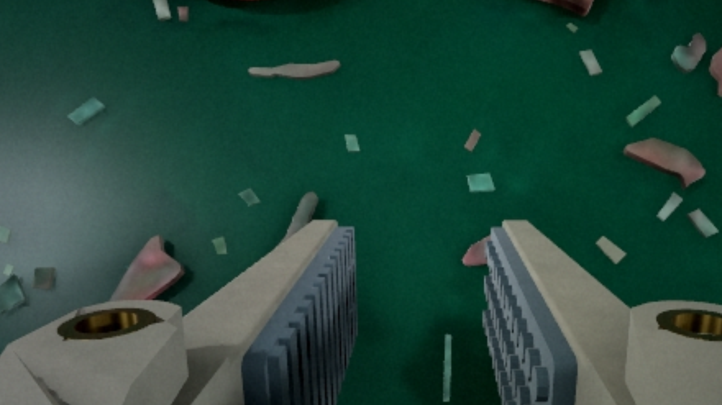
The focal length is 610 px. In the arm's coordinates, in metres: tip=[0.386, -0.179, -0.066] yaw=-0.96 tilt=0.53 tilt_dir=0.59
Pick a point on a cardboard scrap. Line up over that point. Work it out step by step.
Cardboard scrap: pixel (145, 274)
Where the gripper would land: (419, 311)
Gap right in the picture ≈ -0.056 m
Gap up in the picture ≈ 0.007 m
Picture right, in the arm's axes = (cos(yaw), sin(yaw)) = (cos(-0.96), sin(-0.96)) = (0.574, -0.819)
Picture up, in the arm's axes = (-sin(yaw), cos(yaw)) = (0.819, 0.574)
Move = gap right * picture right + gap up * picture up = -0.056 * (0.574, -0.819) + 0.007 * (0.819, 0.574) = (-0.026, 0.050) m
New position = tip + move = (0.386, -0.179) + (-0.026, 0.050) = (0.360, -0.129) m
Length of the move = sqrt((-0.026)^2 + 0.050^2) = 0.056 m
Lined up before moving (within 0.02 m)? 0.056 >= 0.02, so no
